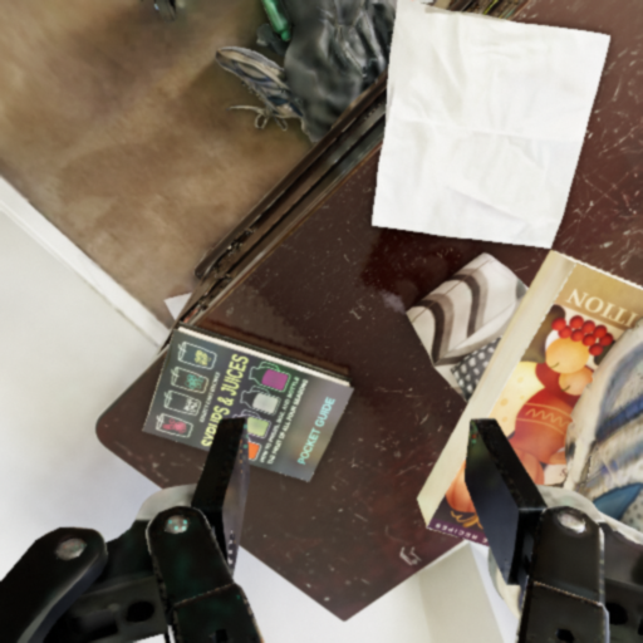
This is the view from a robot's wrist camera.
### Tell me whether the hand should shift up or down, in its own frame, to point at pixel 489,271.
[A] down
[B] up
[A]

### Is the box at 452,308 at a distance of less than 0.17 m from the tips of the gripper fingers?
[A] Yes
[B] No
[B]

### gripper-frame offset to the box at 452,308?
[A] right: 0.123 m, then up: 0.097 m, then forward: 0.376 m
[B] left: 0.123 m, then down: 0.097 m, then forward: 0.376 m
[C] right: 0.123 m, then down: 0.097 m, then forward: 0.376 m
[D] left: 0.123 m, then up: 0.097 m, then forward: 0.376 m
[C]

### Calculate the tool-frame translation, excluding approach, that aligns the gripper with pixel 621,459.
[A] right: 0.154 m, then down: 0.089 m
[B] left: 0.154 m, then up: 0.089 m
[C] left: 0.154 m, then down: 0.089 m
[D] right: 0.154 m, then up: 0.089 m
[A]

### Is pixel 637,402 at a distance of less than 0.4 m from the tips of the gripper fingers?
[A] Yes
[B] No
[A]

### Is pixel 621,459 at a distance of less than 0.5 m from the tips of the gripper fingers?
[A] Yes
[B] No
[A]

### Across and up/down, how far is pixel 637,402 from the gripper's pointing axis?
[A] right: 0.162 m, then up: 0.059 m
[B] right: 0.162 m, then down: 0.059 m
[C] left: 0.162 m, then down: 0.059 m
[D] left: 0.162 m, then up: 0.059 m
[B]

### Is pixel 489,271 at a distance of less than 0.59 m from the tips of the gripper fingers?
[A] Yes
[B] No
[A]

